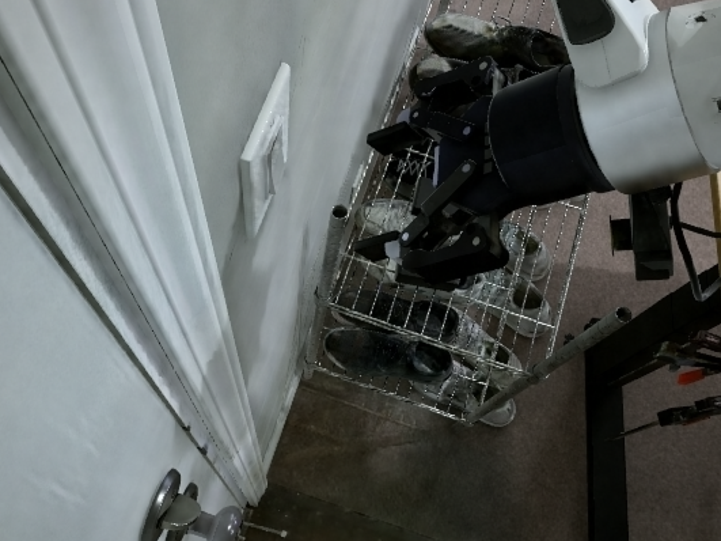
the wire shelf rack at (325, 297) observed depth	46.1 inches
depth of the black shoe at (380, 347)	60.3 inches
point (52, 374) camera range	11.3 inches
point (599, 345) distance from viewpoint	67.6 inches
farther from viewpoint point (12, 193) vs the light switch at (277, 99)	the light switch at (277, 99)
